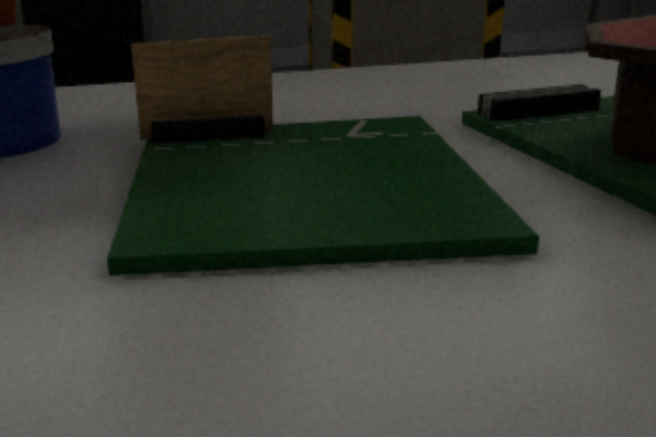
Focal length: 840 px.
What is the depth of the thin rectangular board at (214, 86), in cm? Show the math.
Real size ≈ 7.2 cm
Opposite edges: (136, 91), (272, 83)
Apparent size = sqrt((272 - 136)^2 + (91 - 83)^2) = 136 px
Distance from the camera = focal length * real size / apparent size = 840 * 7.2 / 136 = 44.5 cm
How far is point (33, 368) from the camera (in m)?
0.244
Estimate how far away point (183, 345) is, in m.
0.252
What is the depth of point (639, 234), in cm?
30.9
